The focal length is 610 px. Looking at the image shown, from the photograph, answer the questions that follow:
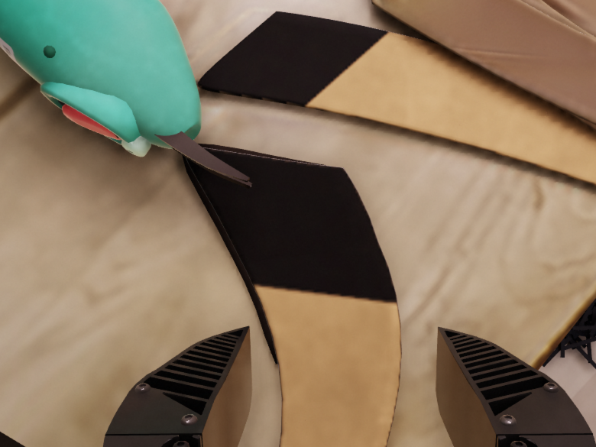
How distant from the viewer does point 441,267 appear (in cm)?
22.8

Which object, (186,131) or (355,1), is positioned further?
(355,1)

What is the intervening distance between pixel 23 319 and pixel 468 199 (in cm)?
17.2

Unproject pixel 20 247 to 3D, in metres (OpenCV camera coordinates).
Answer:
(-0.105, 0.009, 0.238)

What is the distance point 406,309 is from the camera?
0.227m

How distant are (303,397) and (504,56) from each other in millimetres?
148

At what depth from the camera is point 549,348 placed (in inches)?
8.72

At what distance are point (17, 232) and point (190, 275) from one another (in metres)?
0.068

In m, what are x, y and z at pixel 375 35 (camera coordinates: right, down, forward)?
(0.031, -0.074, 0.240)

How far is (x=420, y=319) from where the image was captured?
0.741 feet

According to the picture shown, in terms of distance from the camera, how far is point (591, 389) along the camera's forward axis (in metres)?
0.715

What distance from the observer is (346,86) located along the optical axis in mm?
237

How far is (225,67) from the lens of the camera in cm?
24.0

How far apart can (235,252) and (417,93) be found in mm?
93

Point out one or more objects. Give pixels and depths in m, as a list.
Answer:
- green electric cutter (73, 35): 0.207 m

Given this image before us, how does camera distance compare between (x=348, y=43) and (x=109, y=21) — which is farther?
(x=348, y=43)

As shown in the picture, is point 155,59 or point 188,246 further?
point 188,246

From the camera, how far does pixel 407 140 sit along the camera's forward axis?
0.236 metres
